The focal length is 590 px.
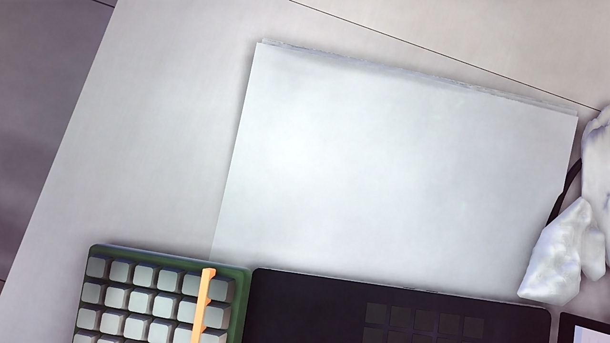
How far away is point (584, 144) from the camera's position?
0.486m

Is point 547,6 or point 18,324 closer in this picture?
point 18,324

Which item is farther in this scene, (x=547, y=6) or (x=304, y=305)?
(x=547, y=6)

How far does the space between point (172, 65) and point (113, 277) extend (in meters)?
0.177

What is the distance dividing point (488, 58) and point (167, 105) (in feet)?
0.885

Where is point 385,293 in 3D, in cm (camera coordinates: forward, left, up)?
(46.3, -6.3, -9.5)

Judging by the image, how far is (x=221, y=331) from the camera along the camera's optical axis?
42.4cm

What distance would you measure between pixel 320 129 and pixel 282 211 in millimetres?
74

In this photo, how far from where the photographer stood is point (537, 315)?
46.1 centimetres

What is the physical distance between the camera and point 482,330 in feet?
1.509

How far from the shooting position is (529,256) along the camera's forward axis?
483mm

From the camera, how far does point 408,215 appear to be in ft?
1.586

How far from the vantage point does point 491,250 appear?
483 mm

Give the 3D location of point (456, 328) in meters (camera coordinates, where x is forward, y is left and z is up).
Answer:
(0.460, -0.118, -0.122)

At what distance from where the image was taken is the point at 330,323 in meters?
0.461

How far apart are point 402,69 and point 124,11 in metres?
0.235

